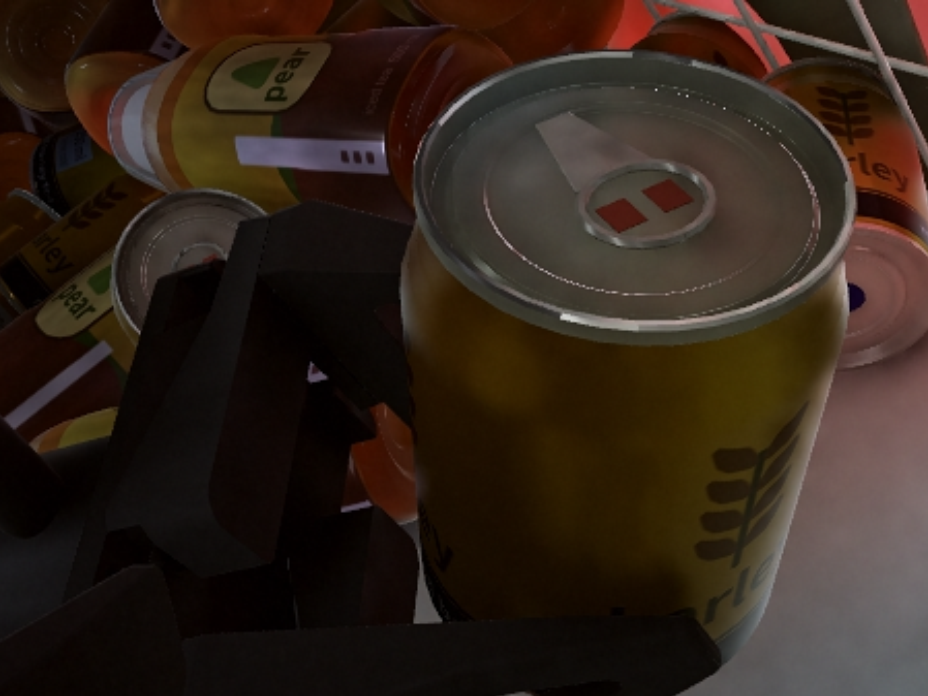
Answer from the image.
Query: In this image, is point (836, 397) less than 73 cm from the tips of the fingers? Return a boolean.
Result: true
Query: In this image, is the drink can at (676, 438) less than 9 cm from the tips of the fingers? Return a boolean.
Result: true
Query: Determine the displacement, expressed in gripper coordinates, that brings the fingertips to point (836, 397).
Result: right by 7.0 cm, then down by 13.8 cm, then forward by 26.2 cm
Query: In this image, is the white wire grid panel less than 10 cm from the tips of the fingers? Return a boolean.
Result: false
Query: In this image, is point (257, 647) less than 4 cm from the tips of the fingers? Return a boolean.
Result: false
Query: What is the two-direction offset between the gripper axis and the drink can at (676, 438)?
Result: right by 0.5 cm, then down by 1.1 cm
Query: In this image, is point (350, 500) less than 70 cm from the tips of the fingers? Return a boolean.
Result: true
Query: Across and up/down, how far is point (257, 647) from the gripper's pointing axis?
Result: left by 5.5 cm, then down by 5.1 cm
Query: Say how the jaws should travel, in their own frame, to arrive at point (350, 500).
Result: left by 8.7 cm, then down by 16.6 cm, then forward by 23.4 cm
